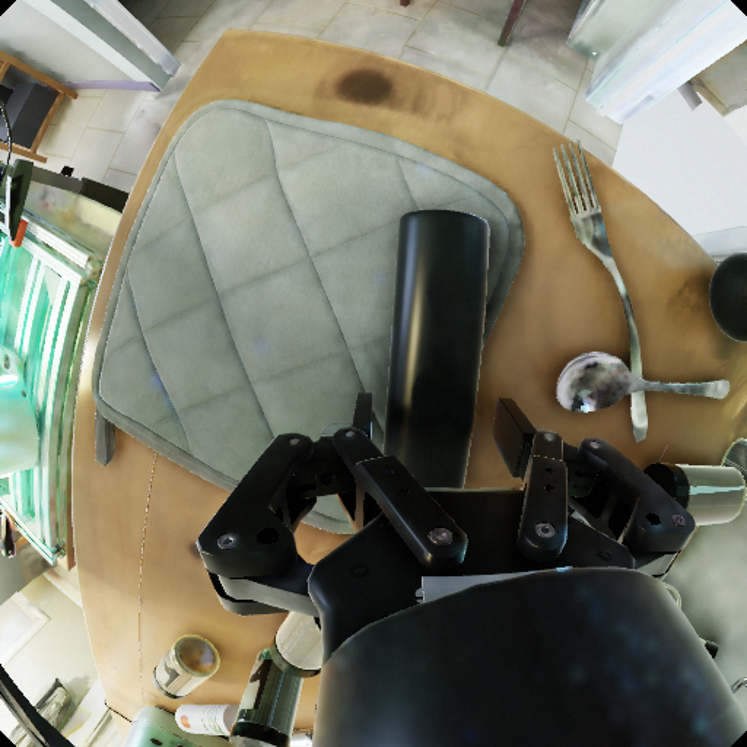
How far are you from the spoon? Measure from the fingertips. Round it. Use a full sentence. The gap between the jaw tips and the spoon is about 9 cm.
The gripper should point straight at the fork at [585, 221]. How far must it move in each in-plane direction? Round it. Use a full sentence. To center the fork at [585, 221] on the tool axis, the gripper moves 9 cm to the right and 10 cm up.
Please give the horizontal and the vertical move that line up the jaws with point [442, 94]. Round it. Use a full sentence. Relative to where the gripper currently aims, point [442, 94] lies 1 cm to the right and 17 cm up.
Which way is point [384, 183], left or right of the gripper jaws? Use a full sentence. Compared with the jaws, point [384, 183] is off to the left.
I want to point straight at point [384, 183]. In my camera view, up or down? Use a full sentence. Going by the hand-eye camera, the hand must shift toward point [384, 183] up.
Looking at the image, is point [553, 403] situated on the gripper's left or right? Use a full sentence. To grasp point [553, 403], the jaws have to slide right.
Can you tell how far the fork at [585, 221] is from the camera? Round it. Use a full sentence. In camera coordinates, the fork at [585, 221] has a depth of 16 cm.
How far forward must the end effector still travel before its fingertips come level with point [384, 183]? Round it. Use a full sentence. Counting only the direction the gripper points, point [384, 183] is ahead of the jaw tips by 2 cm.
